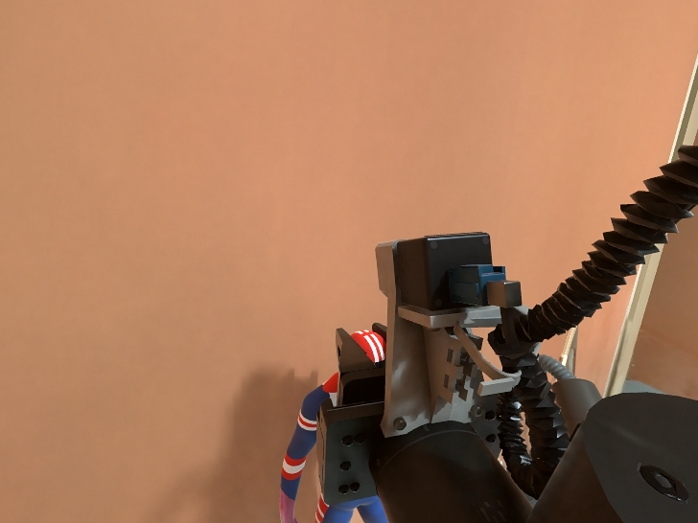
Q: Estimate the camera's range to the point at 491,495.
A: 119 mm.
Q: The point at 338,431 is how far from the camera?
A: 137 mm.
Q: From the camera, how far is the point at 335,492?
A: 156 mm.
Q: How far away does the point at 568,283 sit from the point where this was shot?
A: 88 mm.
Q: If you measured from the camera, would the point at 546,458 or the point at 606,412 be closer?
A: The point at 606,412.
